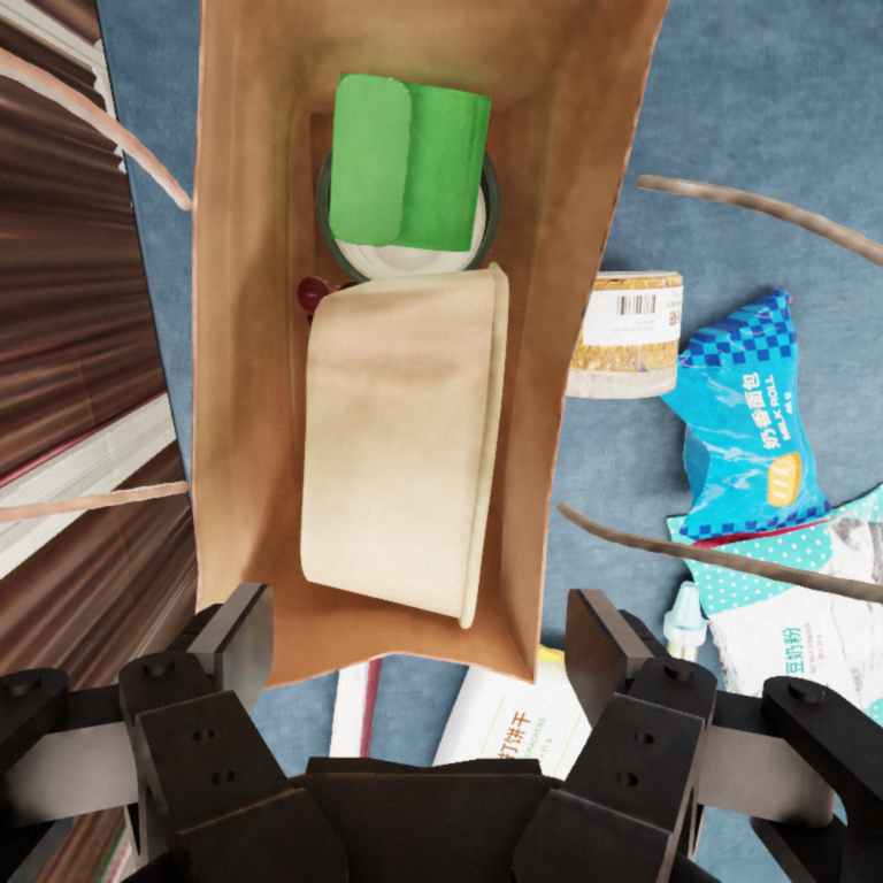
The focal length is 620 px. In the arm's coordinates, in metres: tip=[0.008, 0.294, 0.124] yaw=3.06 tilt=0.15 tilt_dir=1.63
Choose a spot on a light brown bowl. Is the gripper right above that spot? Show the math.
Light brown bowl: at (424, 499)
Spot straight below the gripper: (418, 552)
Offset right in the image ≈ 0.002 m
Offset up in the image ≈ 0.017 m
Image right, in the arm's axes = (cos(yaw), sin(yaw)) = (cos(3.06), sin(3.06)) = (-0.997, 0.082)
Image up, in the arm's axes = (-sin(yaw), cos(yaw)) = (-0.082, -0.997)
Move = offset right * image right + offset up * image up = 0.002 * (-0.997, 0.082) + 0.017 * (-0.082, -0.997) = (-0.003, -0.017) m
New position = tip + move = (0.008, 0.294) + (-0.003, -0.017) = (0.005, 0.277) m
Distance to move = sqrt((-0.003)^2 + (-0.017)^2) = 0.017 m
Lined up (within 0.02 m)? 0.017 < 0.02, so yes
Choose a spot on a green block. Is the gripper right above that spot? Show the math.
Green block: at (415, 159)
Spot straight below the gripper: (418, 552)
Offset right in the image ≈ -0.002 m
Offset up in the image ≈ 0.122 m
Image right, in the arm's axes = (cos(yaw), sin(yaw)) = (cos(3.06), sin(3.06)) = (-0.997, 0.082)
Image up, in the arm's axes = (-sin(yaw), cos(yaw)) = (-0.082, -0.997)
Move = offset right * image right + offset up * image up = -0.002 * (-0.997, 0.082) + 0.122 * (-0.082, -0.997) = (-0.008, -0.122) m
New position = tip + move = (0.008, 0.294) + (-0.008, -0.122) = (0.000, 0.172) m
Distance to move = sqrt((-0.008)^2 + (-0.122)^2) = 0.122 m
Lined up (within 0.02 m)? 0.122 >= 0.02, so no
